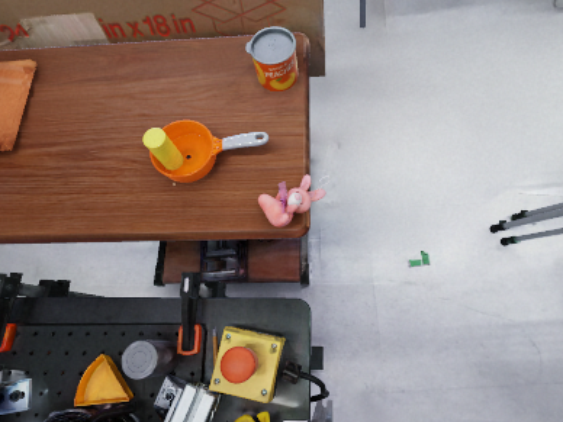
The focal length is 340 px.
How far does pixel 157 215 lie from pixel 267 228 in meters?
0.157

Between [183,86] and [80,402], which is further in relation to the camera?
[183,86]

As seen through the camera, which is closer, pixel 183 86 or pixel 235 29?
pixel 183 86

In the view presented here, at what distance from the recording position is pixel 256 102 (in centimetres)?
54.6

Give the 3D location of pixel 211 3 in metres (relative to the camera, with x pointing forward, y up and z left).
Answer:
(0.596, 0.327, 0.108)

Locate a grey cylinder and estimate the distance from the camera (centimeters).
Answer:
(161, 363), 40.2 centimeters

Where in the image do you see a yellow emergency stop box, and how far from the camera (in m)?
[240,354], 0.355 m

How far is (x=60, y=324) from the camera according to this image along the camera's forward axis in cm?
50.1

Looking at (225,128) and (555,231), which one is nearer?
(225,128)

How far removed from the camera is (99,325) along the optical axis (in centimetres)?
48.1

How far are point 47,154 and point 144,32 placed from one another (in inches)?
10.44

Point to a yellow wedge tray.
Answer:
(93,390)

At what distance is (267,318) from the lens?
1.521 ft

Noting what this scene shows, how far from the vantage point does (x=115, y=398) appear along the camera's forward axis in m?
0.436

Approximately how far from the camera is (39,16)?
63.6 cm

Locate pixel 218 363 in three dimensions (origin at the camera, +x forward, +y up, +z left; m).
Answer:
(0.398, -0.182, 0.072)

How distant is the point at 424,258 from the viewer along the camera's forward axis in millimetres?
1148

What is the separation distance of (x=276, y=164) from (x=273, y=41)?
0.177m

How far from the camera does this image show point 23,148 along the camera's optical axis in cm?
57.0

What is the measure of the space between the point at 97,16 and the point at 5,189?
31.9cm
